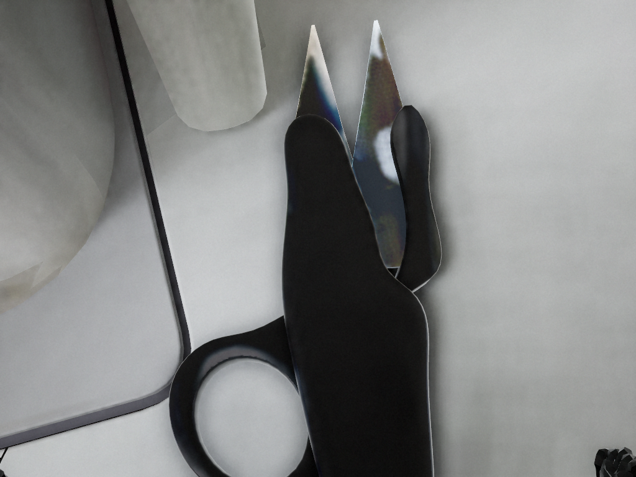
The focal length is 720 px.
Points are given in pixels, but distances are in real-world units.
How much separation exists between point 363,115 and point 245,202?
0.031 m

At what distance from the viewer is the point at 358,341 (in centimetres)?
13.7

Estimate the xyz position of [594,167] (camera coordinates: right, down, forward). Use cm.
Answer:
(6.0, -1.6, 15.8)

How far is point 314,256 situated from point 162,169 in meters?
0.042

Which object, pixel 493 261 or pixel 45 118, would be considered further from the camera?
pixel 493 261

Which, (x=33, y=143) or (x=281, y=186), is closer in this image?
(x=33, y=143)

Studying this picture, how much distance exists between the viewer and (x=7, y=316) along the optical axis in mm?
149

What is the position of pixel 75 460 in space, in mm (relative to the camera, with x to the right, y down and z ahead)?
(-48, 44, 142)

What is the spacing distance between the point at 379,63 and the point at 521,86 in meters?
0.033

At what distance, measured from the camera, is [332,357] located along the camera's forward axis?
136mm

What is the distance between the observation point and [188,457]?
0.133m

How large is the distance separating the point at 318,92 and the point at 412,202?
32 millimetres

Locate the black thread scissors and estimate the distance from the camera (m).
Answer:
(331, 323), 0.137 m

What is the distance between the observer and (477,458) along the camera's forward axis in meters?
0.143

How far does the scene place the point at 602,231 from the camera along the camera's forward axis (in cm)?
15.5

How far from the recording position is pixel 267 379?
0.146 metres

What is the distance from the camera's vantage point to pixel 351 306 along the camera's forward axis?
0.453ft
